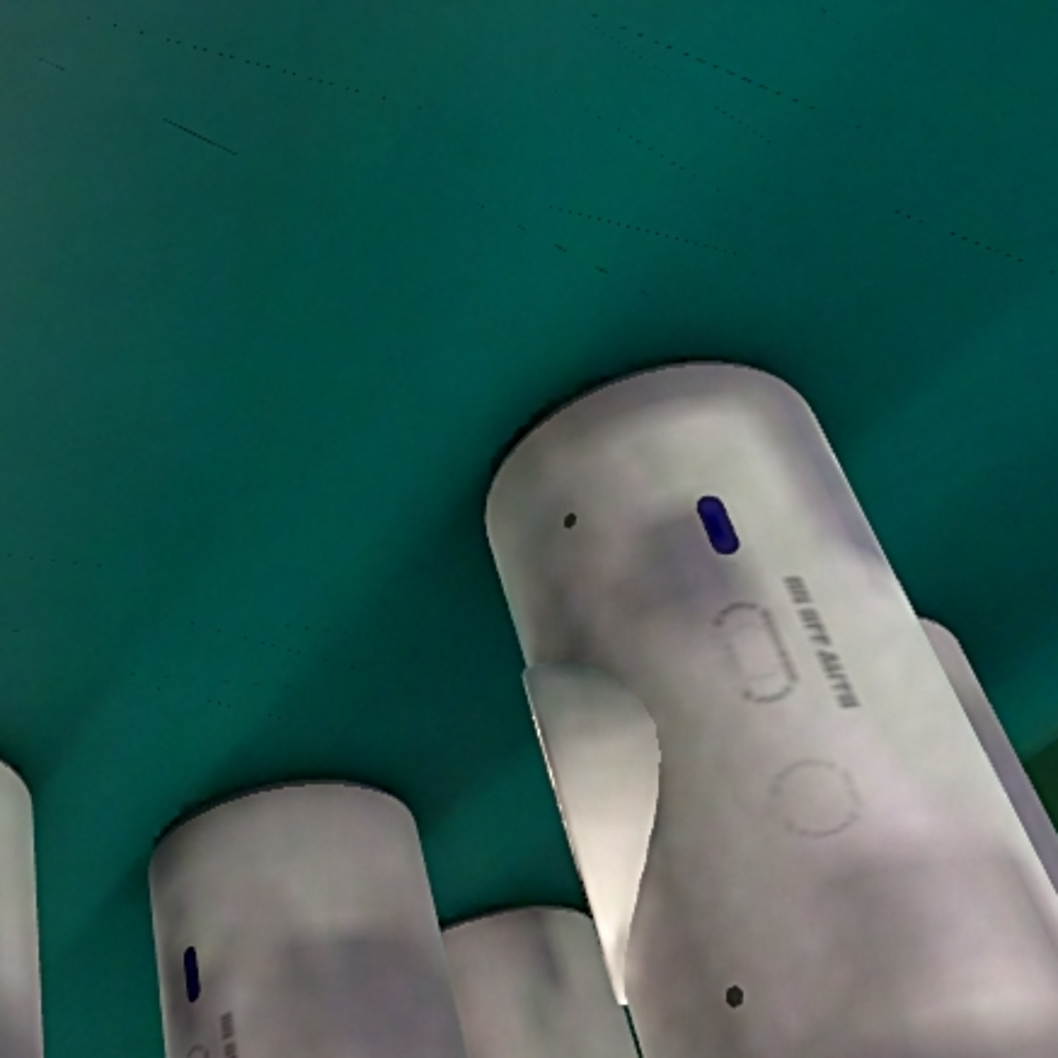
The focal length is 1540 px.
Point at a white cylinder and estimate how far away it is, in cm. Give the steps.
Pixel: (838, 788)
Edges: (598, 936), (980, 745)
Span in the image = √((980 − 598)² + (936 − 745)²) = 427 px
Physical span ≈ 4.6 cm
Depth = focal length × physical span / span in the image = 1540 × 4.6 / 427 = 16.6 cm
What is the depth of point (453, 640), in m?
0.237
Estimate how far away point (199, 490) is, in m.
0.199
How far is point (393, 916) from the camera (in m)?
0.247
